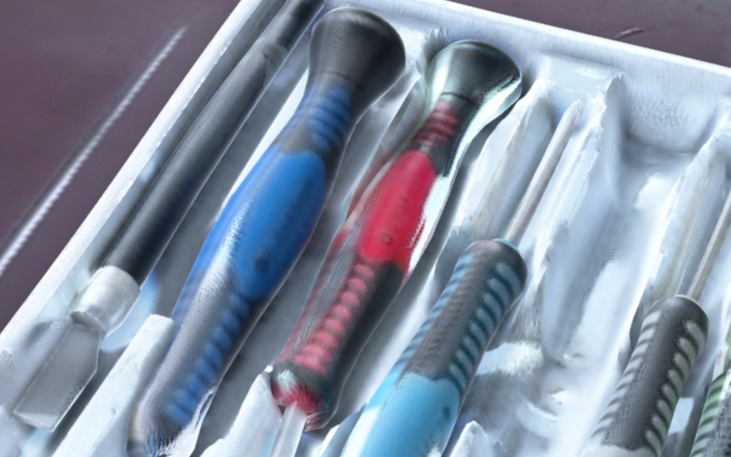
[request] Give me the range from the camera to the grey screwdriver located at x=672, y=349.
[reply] 38.0cm.
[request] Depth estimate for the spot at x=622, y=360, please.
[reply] 39.0cm.
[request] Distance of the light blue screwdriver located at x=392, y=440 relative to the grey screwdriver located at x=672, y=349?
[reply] 5.1cm.
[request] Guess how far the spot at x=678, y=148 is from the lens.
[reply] 44.4cm.
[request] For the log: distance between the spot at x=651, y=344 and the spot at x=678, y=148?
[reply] 7.4cm.
